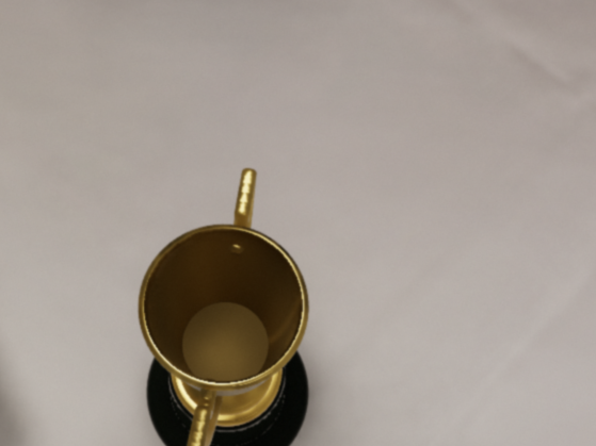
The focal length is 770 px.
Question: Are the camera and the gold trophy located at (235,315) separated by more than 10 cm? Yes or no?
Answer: yes

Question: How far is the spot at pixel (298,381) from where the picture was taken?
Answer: 23 cm

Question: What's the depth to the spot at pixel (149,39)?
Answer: 27 cm

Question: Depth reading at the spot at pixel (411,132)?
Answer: 27 cm

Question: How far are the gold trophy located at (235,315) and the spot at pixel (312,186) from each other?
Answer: 9 cm

